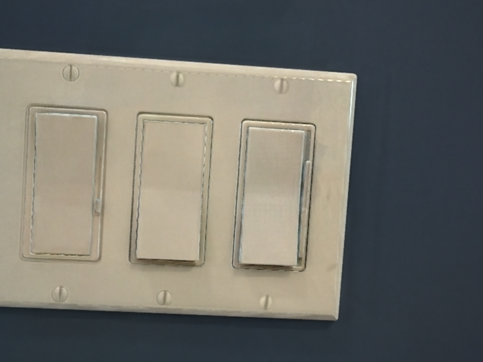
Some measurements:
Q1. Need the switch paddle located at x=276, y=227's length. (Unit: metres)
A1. Around 0.060 m, longest side.

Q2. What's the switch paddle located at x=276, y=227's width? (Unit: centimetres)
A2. Approximately 2.5 cm.

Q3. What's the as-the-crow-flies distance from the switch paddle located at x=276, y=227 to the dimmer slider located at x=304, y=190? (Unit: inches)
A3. Looks like 0.8 in.

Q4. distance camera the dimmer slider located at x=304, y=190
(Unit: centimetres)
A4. About 28.6 cm from the camera.

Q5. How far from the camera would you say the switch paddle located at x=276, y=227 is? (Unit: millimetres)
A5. Estimated at 285 mm.

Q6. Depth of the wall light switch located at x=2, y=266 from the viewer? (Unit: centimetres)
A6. Estimated at 28.1 cm.

